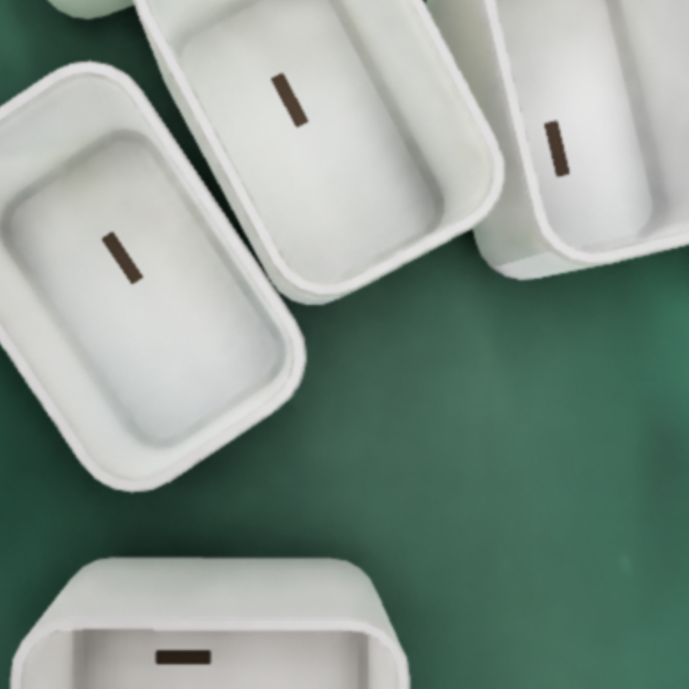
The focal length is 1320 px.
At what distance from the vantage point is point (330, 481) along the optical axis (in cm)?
19.2

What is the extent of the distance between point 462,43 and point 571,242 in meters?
0.039

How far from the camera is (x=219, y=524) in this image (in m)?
0.191

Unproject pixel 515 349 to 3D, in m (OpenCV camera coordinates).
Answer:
(0.025, 0.001, 0.194)

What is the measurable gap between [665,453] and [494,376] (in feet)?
0.090

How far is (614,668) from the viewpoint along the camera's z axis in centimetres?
19.5

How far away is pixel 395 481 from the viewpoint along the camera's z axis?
0.193 metres

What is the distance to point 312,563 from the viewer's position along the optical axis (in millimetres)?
185

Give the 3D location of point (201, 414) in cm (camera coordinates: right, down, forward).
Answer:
(-2.0, 1.0, 18.8)

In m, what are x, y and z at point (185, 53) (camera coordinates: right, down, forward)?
(-0.023, -0.041, 0.188)

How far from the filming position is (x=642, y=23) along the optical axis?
183mm

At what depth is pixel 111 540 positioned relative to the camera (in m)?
0.190

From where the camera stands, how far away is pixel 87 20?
0.190 metres

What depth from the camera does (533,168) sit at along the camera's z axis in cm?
15.0
